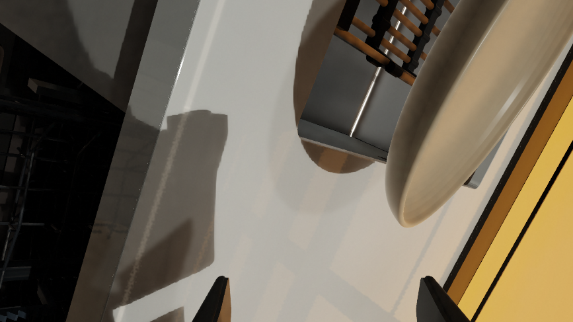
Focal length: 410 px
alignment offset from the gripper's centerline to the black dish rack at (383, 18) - right: 9 centimetres / up: 6 centimetres
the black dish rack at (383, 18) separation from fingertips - 38 centimetres
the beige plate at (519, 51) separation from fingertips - 26 centimetres
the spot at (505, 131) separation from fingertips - 26 centimetres
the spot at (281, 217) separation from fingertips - 20 centimetres
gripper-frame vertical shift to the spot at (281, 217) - down: 7 centimetres
